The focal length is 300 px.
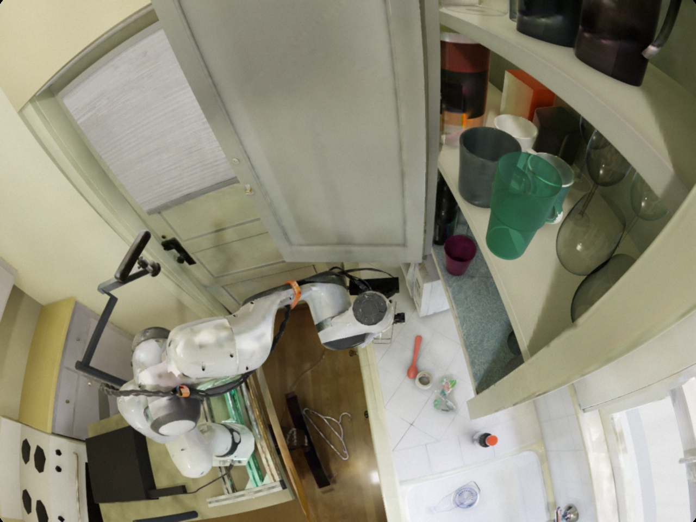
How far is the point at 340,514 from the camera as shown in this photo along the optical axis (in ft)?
4.367

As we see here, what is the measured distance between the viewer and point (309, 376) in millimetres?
1875

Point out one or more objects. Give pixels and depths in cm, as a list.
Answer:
- wine glass [579,254]: 30.7 cm
- green tumbler [530,179]: 34.3 cm
- magenta cup [461,252]: 73.2 cm

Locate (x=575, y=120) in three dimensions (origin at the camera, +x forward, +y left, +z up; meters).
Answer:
(0.417, -0.443, 0.274)

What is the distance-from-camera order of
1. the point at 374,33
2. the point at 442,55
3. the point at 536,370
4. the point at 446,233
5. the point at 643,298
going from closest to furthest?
the point at 643,298 → the point at 536,370 → the point at 374,33 → the point at 442,55 → the point at 446,233

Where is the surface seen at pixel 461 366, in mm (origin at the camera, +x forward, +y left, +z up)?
(925, -389, -361)

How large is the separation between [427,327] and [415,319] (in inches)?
2.14

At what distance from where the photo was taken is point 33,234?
993 mm

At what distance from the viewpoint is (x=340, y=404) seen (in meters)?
1.738

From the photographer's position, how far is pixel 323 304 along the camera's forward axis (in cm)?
63.6

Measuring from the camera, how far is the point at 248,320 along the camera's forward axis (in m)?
0.495

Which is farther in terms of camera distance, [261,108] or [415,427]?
[415,427]

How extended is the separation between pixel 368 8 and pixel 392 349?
0.968 metres

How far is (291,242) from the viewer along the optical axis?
792 mm

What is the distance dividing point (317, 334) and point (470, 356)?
154.2 cm

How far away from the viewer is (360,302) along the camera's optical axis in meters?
0.592

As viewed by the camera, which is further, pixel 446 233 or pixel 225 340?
pixel 446 233

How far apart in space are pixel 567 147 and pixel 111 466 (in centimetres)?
198.0
